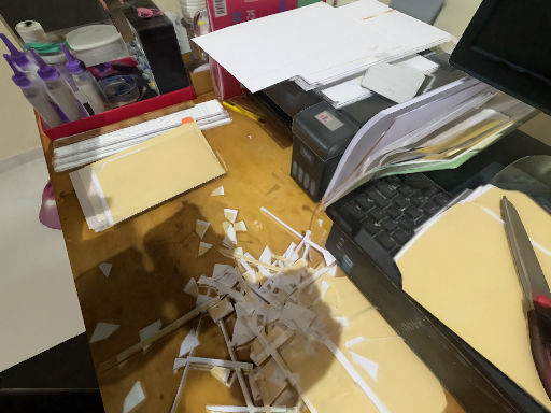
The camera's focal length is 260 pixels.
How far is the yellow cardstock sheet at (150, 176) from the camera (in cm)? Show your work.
True span ≈ 21.4 cm
Edges: (99, 197), (210, 152)
Apparent span = √((210 − 99)² + (197 − 152)²) = 120 px
Distance from the camera = focal length × true span ÷ apparent span = 260 × 21.4 ÷ 120 = 46.4 cm
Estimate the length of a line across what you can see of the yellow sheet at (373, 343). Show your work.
True span ≈ 7.3 cm
Edges: (351, 364), (391, 328)
Apparent span = √((391 − 351)² + (364 − 328)²) = 54 px
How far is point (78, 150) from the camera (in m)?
0.526
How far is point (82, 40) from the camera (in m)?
1.557
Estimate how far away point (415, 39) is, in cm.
47.0
